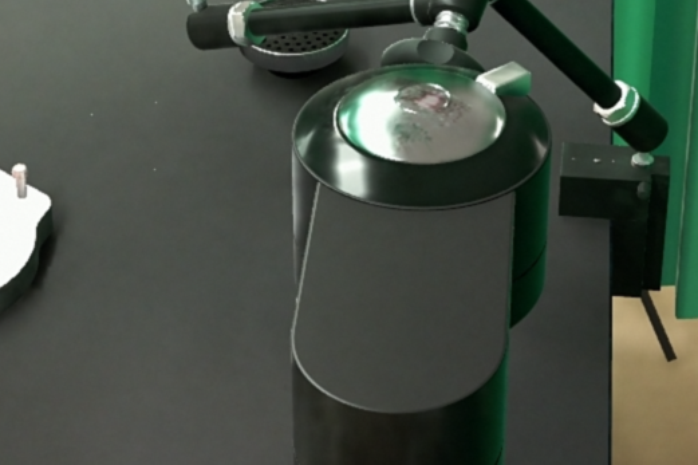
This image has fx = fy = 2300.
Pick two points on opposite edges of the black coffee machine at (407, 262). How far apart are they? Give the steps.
True size ≈ 13.5 cm
Edge pixels: (294, 262), (545, 264)
Size in the image = √((545 - 294)² + (264 - 262)²) = 251 px
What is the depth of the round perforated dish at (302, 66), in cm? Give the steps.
True size ≈ 7.1 cm
Edge pixels: (255, 65), (345, 50)
Size in the image = √((345 - 255)² + (65 - 50)²) = 91 px
Distance = focal length × true size / size in the image = 2300 × 7.1 / 91 = 179.5 cm
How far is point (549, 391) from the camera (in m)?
1.501
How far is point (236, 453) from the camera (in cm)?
144.9
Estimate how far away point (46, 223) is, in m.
1.629
